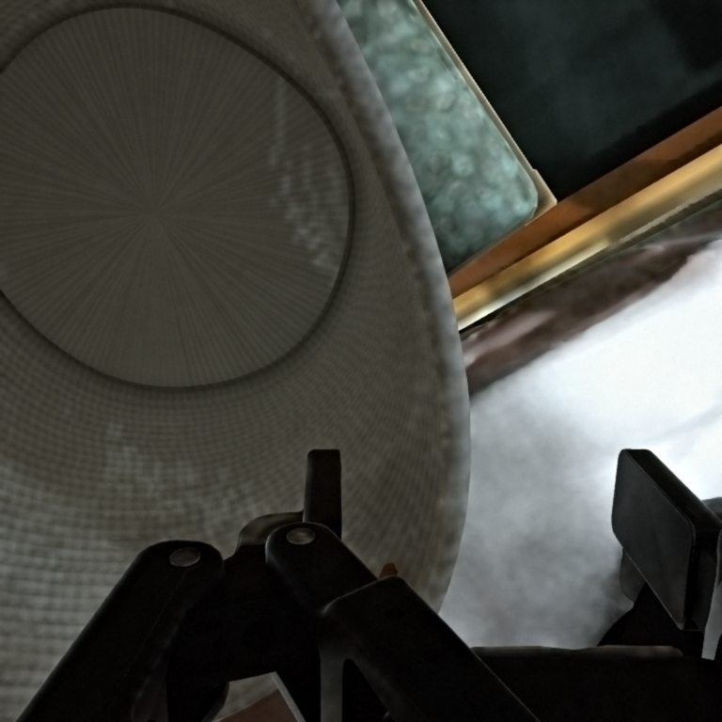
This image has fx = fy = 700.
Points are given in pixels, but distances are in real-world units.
dist the spot at pixel (491, 597) to the spot at pixel (466, 714) = 21.9 inches
the spot at pixel (228, 573) depth estimate = 4.5 inches
camera distance the spot at pixel (721, 63) minus the spot at pixel (627, 500) = 35.1 inches
lens-to-spot at pixel (466, 714) distance = 2.8 inches
